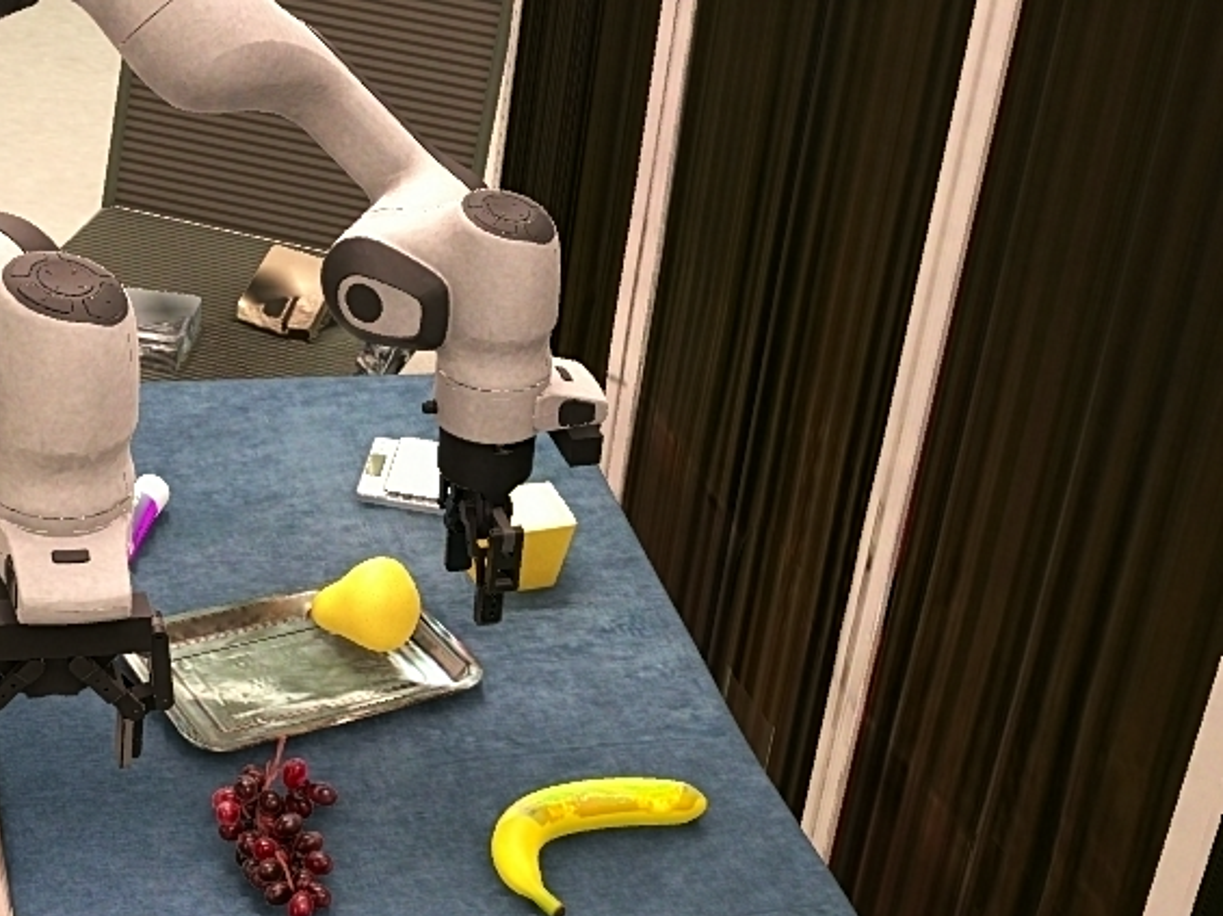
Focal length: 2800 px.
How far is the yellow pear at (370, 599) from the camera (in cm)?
234.3
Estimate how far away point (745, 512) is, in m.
2.696
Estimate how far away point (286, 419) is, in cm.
268.3
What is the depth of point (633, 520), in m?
2.965
